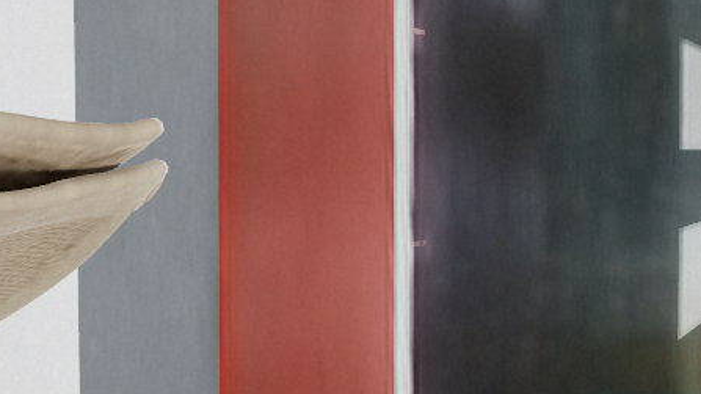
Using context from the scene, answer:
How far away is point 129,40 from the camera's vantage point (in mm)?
2014

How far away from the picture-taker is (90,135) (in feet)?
0.856

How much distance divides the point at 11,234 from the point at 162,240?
1.857 metres

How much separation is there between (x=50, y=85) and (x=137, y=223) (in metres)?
1.508

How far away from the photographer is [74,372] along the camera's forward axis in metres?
0.567

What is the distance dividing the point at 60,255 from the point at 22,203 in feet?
0.205

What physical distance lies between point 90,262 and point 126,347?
167mm

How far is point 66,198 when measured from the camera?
0.851 ft

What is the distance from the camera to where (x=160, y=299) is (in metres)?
2.106

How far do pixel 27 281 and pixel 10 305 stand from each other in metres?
0.013

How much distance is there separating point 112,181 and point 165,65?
1.862 metres

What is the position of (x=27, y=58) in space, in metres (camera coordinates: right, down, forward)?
(-0.132, -0.056, 0.535)

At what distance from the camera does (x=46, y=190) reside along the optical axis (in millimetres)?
253

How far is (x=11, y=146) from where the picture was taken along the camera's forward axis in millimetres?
247

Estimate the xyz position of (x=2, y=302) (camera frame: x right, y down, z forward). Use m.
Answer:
(-0.084, 0.025, 0.313)

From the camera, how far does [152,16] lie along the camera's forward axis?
2.074 meters

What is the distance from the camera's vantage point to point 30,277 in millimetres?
307

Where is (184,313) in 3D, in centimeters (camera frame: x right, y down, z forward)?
(-27.7, 19.2, 217.4)
